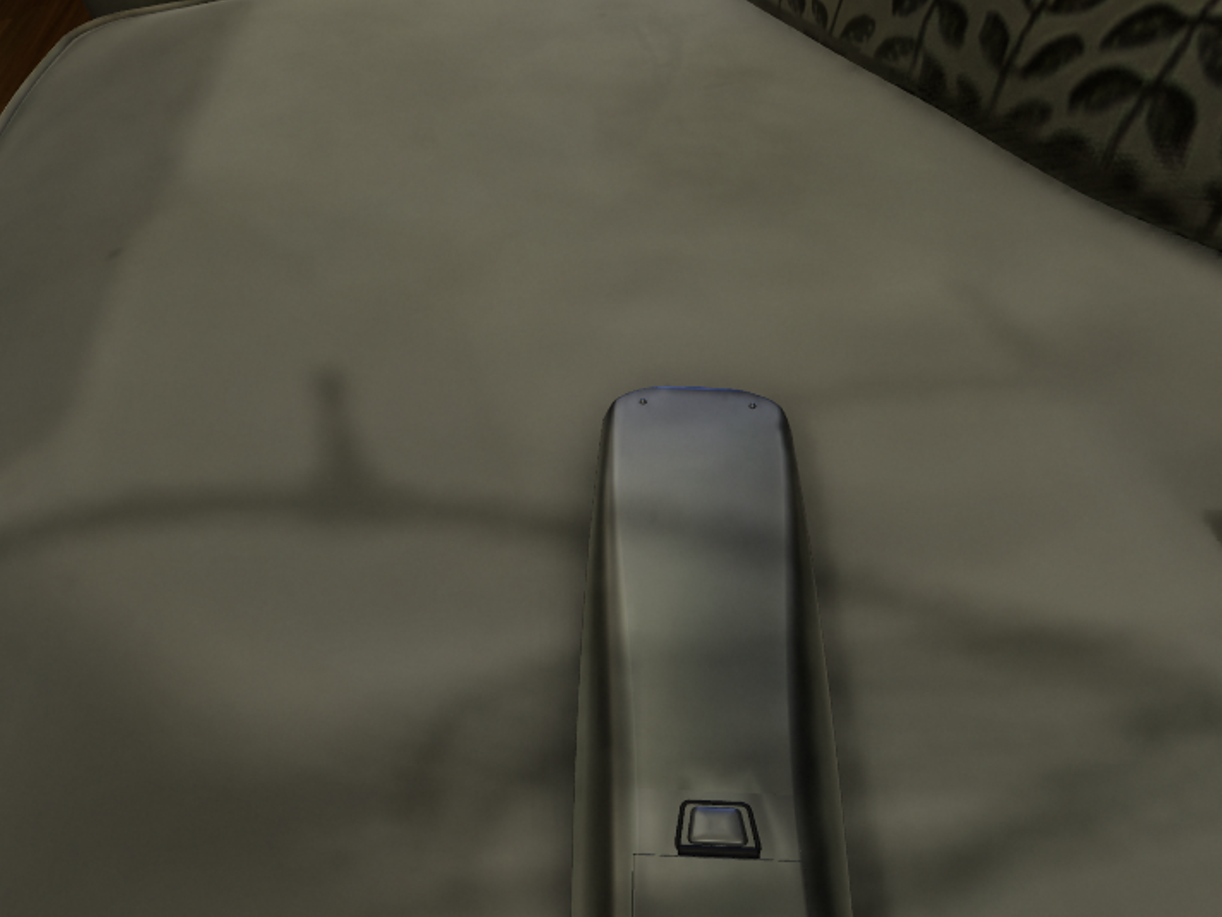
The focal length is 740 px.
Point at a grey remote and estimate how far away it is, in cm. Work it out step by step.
Pixel: (745, 773)
Opposite edges: (571, 837), (845, 837)
Size in pixels = 845 - 571 = 274 px
Physical size ~ 4.3 cm
Distance from the camera = focal length * physical size / size in pixels = 740 * 4.3 / 274 = 11.6 cm
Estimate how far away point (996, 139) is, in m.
0.27
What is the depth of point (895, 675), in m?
0.15
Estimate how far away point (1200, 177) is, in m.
0.22
